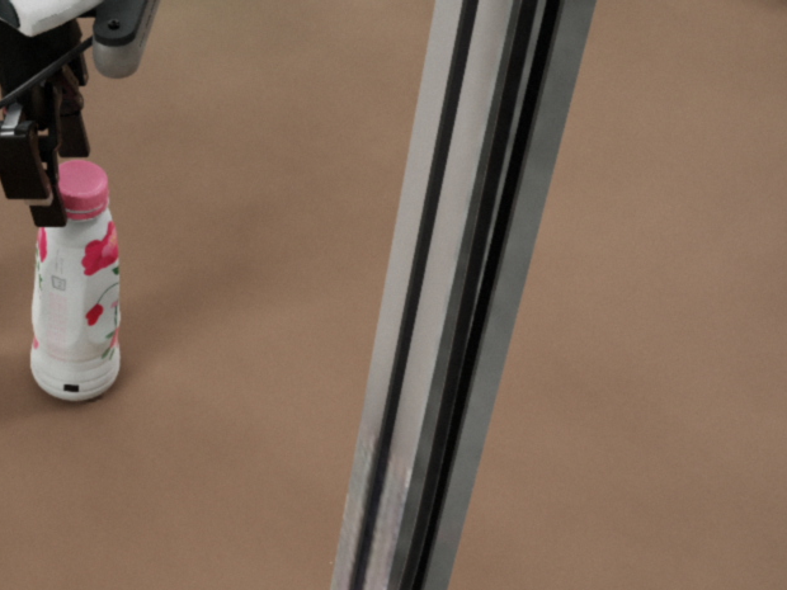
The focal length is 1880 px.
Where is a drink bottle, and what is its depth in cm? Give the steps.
Position in the image: (62, 368)
Opposite edges: (33, 297), (117, 300)
Apparent size = sqrt((117 - 33)^2 + (300 - 297)^2) = 84 px
Real size: about 6.3 cm
Depth = focal length * real size / apparent size = 1880 * 6.3 / 84 = 141.0 cm
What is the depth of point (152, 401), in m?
1.427
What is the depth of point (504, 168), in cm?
66.9
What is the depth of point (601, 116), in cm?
173.9
